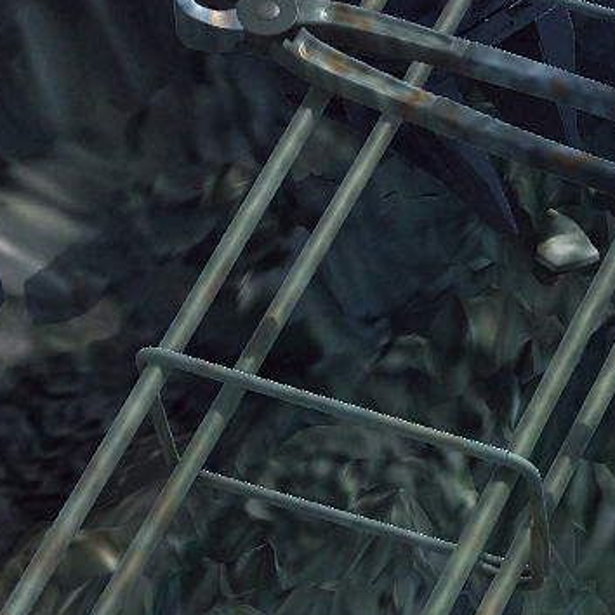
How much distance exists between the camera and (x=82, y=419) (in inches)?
62.11

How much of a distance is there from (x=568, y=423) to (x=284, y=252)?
14.8 cm

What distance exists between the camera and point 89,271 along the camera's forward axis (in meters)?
1.626

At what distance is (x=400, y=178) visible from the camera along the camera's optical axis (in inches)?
62.71

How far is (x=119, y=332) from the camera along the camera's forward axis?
1604mm

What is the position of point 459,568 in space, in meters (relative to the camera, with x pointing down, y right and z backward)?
(0.085, 0.049, -1.167)

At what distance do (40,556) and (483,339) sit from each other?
39.7cm

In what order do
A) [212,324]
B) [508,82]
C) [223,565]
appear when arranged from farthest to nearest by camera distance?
[212,324] > [223,565] > [508,82]

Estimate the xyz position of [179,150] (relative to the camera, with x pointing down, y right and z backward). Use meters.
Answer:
(-0.071, -0.058, -1.637)

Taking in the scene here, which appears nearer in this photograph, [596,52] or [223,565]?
[223,565]

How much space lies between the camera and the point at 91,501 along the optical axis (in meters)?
1.187

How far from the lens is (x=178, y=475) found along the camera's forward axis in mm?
1282

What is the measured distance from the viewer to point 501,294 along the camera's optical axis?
1533 mm

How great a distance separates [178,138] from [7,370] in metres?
0.135

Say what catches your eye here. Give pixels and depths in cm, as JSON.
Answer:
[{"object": "small angular grey-white chunk", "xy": [555, 247], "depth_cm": 155.1}]

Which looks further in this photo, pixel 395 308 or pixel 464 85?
pixel 464 85

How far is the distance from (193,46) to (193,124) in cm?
34.0

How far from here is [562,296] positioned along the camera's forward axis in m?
1.543
